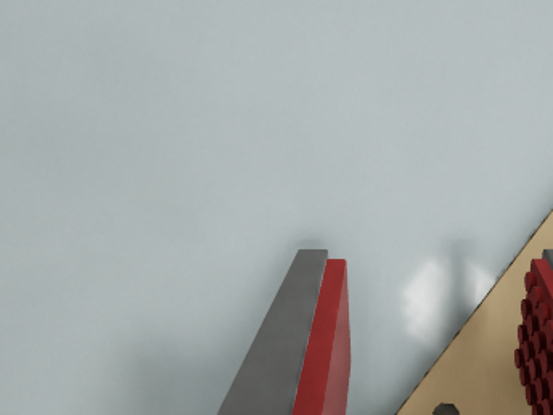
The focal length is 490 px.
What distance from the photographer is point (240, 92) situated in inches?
5.47

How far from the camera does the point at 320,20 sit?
13.7 cm

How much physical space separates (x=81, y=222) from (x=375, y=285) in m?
0.078

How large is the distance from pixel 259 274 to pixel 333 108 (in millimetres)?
48

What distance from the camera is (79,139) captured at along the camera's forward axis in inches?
5.78

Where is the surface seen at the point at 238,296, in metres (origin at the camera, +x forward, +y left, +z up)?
(0.133, 0.008, -0.023)

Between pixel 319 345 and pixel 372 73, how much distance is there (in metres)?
0.092

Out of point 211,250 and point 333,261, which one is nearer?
point 333,261

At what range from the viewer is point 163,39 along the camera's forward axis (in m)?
0.145

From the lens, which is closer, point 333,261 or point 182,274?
point 333,261

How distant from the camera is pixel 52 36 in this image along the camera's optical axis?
0.152 m

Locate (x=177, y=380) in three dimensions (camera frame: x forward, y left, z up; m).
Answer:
(0.134, 0.023, -0.044)

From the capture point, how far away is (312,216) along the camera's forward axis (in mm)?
131

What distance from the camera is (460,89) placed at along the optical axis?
126 mm

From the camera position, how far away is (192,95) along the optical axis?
14.2 centimetres

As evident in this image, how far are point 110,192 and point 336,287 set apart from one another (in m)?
0.090

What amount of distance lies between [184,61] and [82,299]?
0.067 metres

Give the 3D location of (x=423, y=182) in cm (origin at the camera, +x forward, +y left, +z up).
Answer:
(12.5, -3.9, 0.6)

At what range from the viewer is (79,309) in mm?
141

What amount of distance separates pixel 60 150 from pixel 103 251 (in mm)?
30
